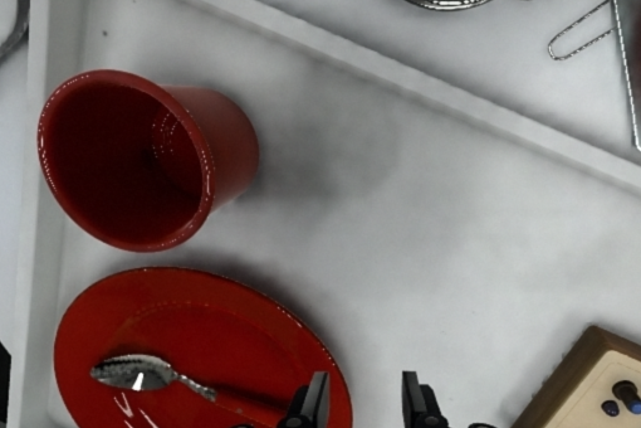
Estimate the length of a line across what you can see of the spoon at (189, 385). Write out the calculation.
True size ≈ 15.6 cm
Edges: (100, 362), (281, 409)
Size in the image = √((281 - 100)² + (409 - 362)²) = 187 px
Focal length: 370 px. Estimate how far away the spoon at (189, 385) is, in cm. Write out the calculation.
Depth = focal length × true size / size in the image = 370 × 15.6 / 187 = 30.9 cm
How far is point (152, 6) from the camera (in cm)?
23.4
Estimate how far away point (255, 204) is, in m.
0.271
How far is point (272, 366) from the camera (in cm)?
31.5
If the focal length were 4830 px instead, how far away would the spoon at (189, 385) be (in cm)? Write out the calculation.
Depth = focal length × true size / size in the image = 4830 × 15.6 / 187 = 402.9 cm
